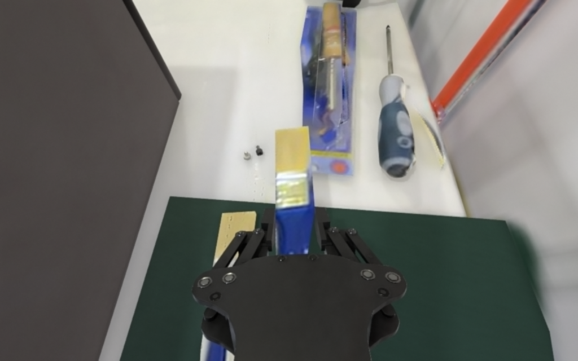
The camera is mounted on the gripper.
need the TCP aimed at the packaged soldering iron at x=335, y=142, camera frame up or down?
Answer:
up
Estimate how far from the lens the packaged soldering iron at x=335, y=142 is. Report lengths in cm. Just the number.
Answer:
25.9
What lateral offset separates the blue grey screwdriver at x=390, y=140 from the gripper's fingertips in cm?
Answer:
right by 9.0
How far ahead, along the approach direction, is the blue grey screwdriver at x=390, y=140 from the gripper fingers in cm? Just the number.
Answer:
7.5
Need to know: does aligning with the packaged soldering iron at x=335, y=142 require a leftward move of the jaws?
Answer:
No
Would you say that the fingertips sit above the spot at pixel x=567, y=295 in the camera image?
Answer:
Yes
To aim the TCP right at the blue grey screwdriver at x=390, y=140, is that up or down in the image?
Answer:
up
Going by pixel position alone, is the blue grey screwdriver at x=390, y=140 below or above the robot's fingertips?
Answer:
Above
